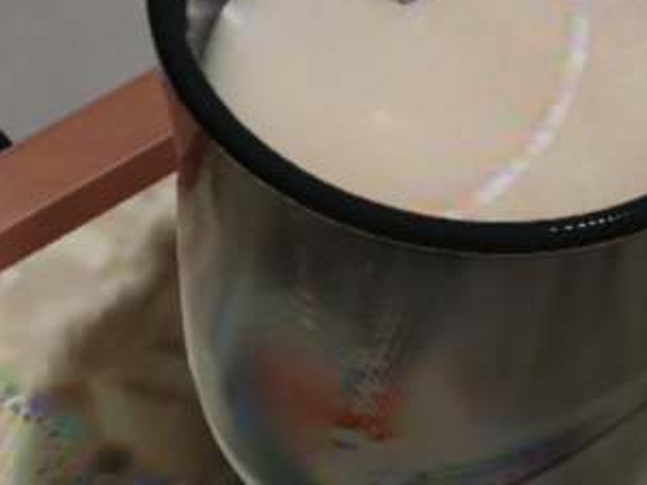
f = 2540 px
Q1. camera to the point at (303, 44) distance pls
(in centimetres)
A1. about 34.2 centimetres

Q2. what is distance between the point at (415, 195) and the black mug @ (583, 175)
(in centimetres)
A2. about 2.2 centimetres

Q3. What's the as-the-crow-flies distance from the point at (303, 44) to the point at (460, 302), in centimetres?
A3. about 5.4 centimetres

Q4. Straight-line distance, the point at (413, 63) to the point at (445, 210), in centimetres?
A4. about 2.4 centimetres

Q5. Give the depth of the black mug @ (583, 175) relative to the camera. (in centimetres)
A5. about 33.0 centimetres

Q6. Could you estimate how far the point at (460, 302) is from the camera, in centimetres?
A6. about 30.4 centimetres

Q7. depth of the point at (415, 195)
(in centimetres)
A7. about 32.8 centimetres

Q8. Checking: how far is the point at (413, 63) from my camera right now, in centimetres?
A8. about 34.0 centimetres

